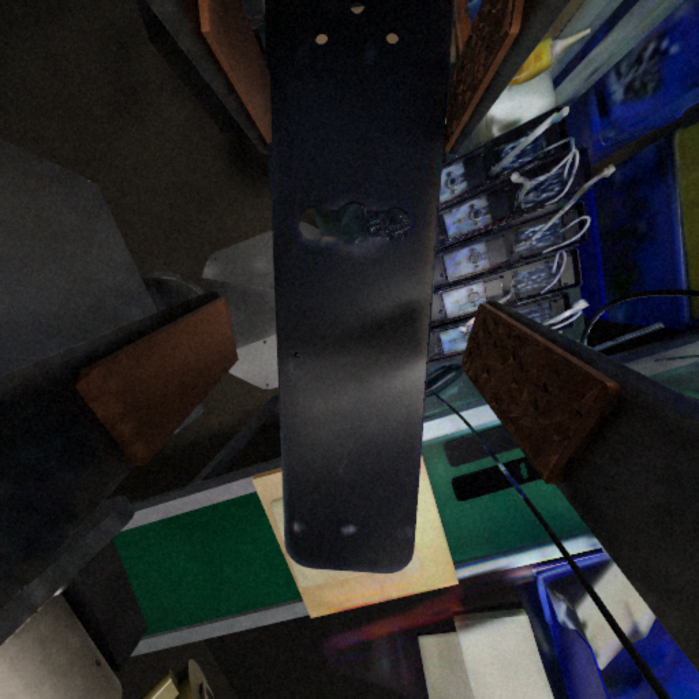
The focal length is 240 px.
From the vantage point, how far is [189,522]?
27.67 inches

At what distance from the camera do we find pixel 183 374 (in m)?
0.063

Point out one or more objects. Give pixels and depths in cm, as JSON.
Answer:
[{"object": "black housing", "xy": [501, 154], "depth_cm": 45.1}]

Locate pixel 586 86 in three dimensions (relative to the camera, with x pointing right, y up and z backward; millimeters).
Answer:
(393, 436, -402)

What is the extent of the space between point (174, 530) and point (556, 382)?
3.314 feet

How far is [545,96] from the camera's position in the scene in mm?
424

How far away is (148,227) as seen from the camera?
1282 millimetres

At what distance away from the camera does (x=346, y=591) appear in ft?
2.181

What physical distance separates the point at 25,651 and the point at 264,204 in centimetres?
145.1

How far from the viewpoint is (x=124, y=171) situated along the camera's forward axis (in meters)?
1.236

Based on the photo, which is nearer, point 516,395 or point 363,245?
point 516,395

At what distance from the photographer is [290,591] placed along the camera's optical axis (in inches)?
28.95

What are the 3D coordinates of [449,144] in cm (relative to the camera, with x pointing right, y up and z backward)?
(4.1, 8.3, -9.8)

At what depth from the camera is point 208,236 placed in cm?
127.8

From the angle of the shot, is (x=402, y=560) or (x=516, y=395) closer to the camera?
(x=516, y=395)

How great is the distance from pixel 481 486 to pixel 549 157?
72.7 cm

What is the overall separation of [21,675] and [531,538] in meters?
0.930

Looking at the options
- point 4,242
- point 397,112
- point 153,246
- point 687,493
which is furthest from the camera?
point 153,246
